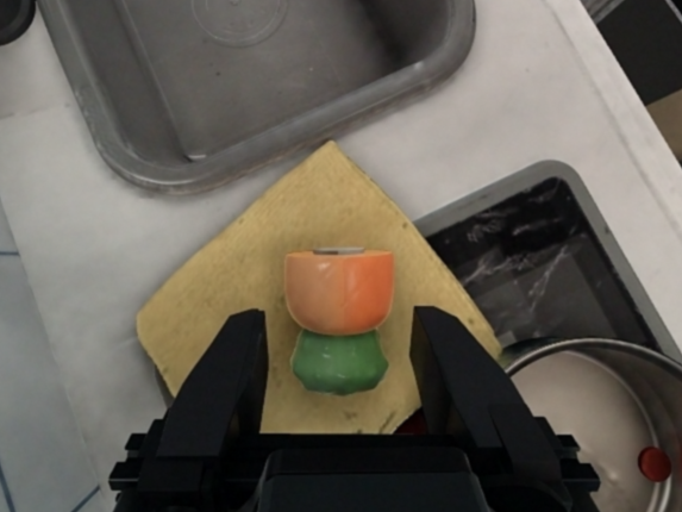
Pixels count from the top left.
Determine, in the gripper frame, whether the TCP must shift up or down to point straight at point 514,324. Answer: down
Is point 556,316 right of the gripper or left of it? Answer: right
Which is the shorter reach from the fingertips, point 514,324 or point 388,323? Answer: point 388,323
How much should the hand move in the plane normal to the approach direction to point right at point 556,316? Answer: 8.7 cm right and 1.3 cm down
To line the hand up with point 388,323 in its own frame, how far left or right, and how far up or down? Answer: 1.8 cm right and 1.2 cm down
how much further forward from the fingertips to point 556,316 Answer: 2.8 cm
